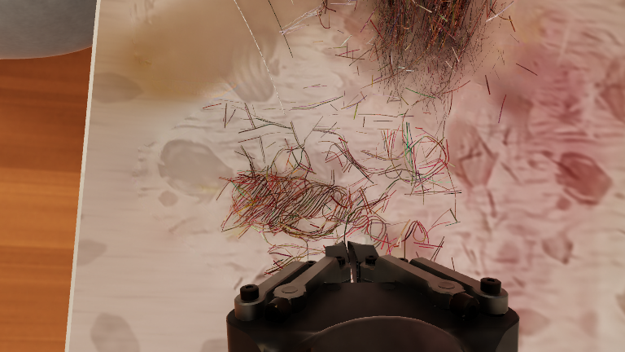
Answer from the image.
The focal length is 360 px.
How long would a straight line from point 386,337 to point 50,149 be?
Options: 127.1 cm | 68.7 cm
Answer: 68.7 cm
Of the two, point 386,337 and point 219,310, which one is farther back?
Options: point 219,310 | point 386,337
Answer: point 219,310
Verify: point 386,74 has smaller depth from the camera than point 50,149.
Options: Yes | No
Answer: Yes
What is the depth value of point 439,223?
Options: 34.4 cm | 17.1 cm | 69.0 cm
Answer: 34.4 cm
What's the camera depth reading for point 501,186?
Options: 159.1 cm | 35.3 cm | 16.6 cm | 74.9 cm
Answer: 35.3 cm
